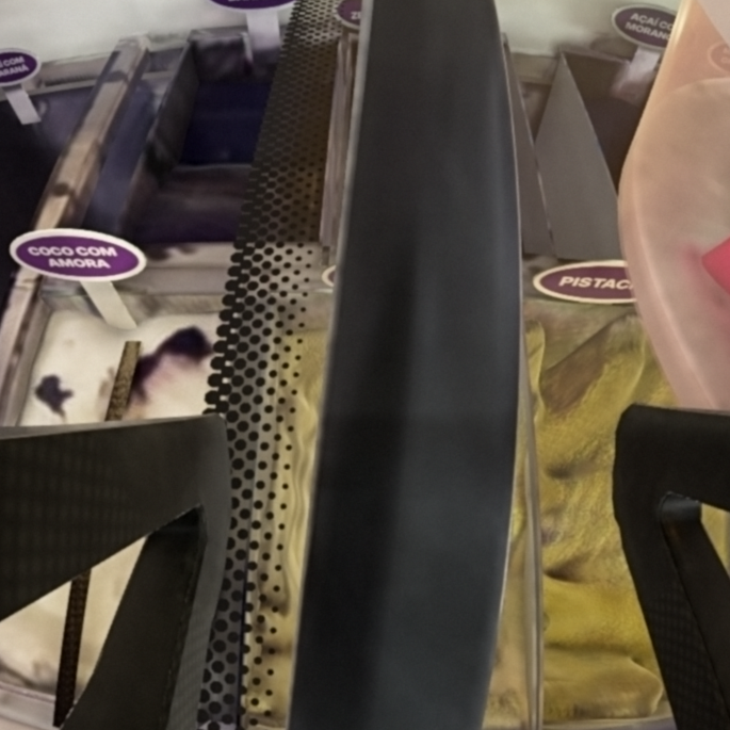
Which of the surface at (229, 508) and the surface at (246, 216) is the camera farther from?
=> the surface at (246, 216)
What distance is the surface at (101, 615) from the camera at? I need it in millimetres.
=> about 237 millimeters
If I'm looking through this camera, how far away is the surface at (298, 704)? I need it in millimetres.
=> about 71 millimeters
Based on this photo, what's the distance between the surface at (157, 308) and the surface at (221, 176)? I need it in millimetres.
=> about 125 millimeters
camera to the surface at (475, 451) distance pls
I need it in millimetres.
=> about 76 millimeters
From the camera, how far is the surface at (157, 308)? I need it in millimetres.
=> about 283 millimeters
